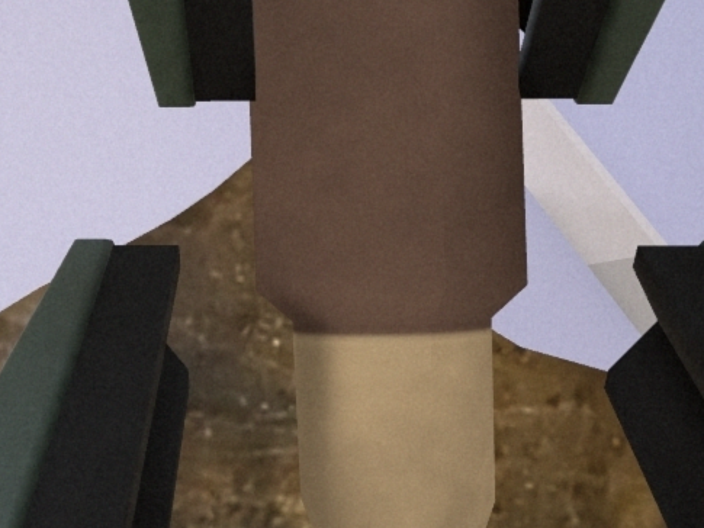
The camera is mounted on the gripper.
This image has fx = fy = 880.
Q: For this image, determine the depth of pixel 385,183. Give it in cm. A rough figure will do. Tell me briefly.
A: About 10 centimetres.
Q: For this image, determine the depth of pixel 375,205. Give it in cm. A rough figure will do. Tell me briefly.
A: About 10 centimetres.
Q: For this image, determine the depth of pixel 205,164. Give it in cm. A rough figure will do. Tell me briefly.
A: About 24 centimetres.
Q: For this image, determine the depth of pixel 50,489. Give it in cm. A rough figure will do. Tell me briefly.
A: About 7 centimetres.
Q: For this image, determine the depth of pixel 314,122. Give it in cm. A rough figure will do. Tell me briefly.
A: About 10 centimetres.
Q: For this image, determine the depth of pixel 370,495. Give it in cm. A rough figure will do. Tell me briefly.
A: About 10 centimetres.
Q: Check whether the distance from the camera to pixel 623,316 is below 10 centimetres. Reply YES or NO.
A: NO
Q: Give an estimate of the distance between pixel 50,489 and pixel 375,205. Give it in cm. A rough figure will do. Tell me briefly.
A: Just about 5 centimetres.
